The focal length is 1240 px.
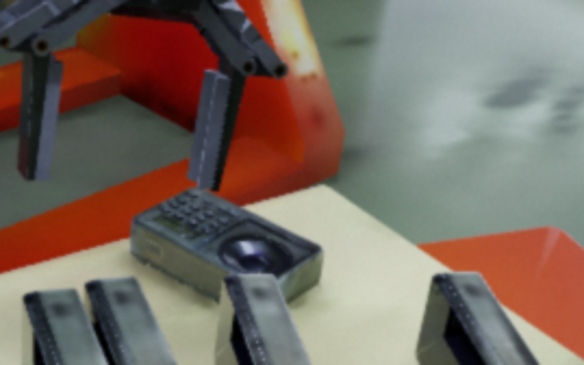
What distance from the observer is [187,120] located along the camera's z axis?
2645 millimetres

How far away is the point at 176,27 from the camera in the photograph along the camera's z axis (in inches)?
102.25

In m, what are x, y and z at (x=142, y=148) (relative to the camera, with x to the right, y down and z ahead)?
(-0.316, -0.070, 2.620)

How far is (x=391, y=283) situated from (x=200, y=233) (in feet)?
0.432

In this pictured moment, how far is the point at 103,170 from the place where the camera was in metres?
2.515

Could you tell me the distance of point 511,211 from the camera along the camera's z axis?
8.469 feet

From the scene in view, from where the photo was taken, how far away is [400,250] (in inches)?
33.53

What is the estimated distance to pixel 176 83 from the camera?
263.4 centimetres

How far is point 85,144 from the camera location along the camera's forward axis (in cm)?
260.5

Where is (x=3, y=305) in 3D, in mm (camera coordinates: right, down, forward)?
(-173, 73, 737)

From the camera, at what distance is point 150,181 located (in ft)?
7.616

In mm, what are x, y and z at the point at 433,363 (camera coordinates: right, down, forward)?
(80, 102, 697)

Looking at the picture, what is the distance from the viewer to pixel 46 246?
2079mm
